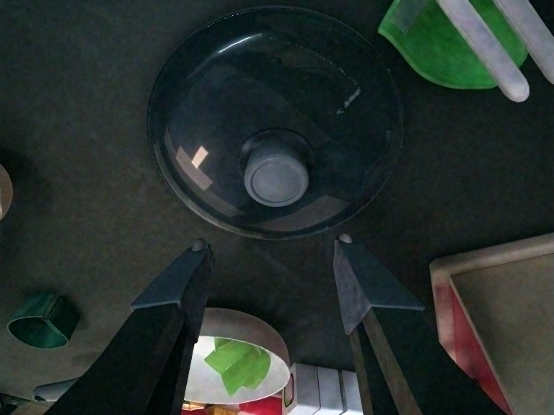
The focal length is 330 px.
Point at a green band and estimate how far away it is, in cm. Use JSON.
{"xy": [37, 330], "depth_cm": 25.0}
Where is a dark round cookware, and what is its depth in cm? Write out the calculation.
Position in the image: (285, 119)
Edges: (189, 36), (362, 209)
Span in the image = sqrt((362 - 189)^2 + (209 - 36)^2) = 245 px
Actual span: about 10.6 cm
Depth = focal length * actual span / span in the image = 330 * 10.6 / 245 = 14.3 cm
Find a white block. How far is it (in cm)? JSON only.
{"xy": [331, 394], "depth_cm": 29.2}
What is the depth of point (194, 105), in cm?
12.9
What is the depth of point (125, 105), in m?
0.14
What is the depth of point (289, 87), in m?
0.12
